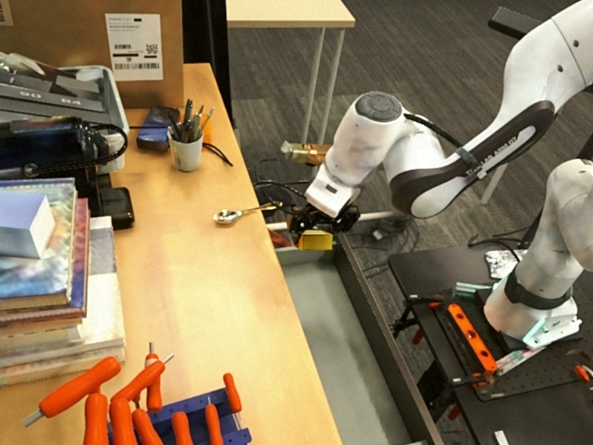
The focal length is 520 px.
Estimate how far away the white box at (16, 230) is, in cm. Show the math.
Physical size ≈ 9.3 cm
Edges: (14, 257), (21, 192)
Size in pixels = √((21 − 14)² + (257 − 192)²) = 65 px
Depth = focal length × physical size ÷ size in pixels = 520 × 9.3 ÷ 65 = 74.4 cm
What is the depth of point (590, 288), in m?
1.399
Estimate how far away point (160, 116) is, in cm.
124.4
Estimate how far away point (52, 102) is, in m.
1.001
